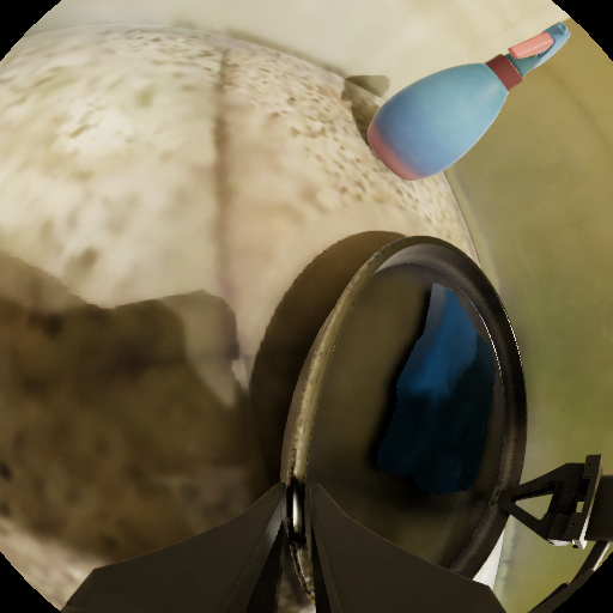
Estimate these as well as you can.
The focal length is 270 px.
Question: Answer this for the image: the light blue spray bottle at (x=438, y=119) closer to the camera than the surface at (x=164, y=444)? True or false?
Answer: false

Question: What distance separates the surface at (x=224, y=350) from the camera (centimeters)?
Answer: Somewhere near 11cm.

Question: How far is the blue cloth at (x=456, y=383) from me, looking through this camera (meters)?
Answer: 0.16m, roughly.

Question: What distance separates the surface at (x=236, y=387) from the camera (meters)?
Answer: Somewhere near 0.10m.

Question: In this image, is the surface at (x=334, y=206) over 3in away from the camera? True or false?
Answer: true

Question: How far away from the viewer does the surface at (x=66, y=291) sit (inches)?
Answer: It's roughly 3in from the lens.

